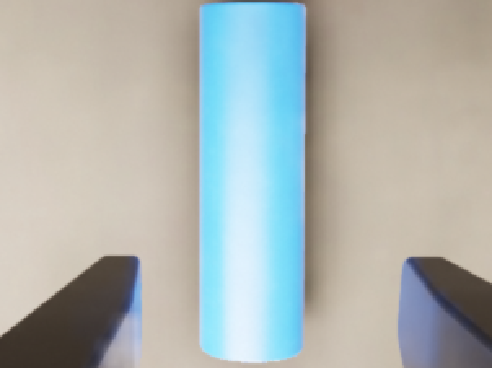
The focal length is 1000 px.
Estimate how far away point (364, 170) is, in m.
0.15
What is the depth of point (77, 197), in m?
0.15
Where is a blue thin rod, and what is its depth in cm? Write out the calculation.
Pixel: (253, 51)
Edges: (253, 2), (253, 361)
Size in the image = 361 - 2 = 359 px
Physical size ≈ 4.9 cm
Depth = focal length · physical size / size in the image = 1000 · 4.9 / 359 = 13.6 cm
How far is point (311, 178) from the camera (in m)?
0.15
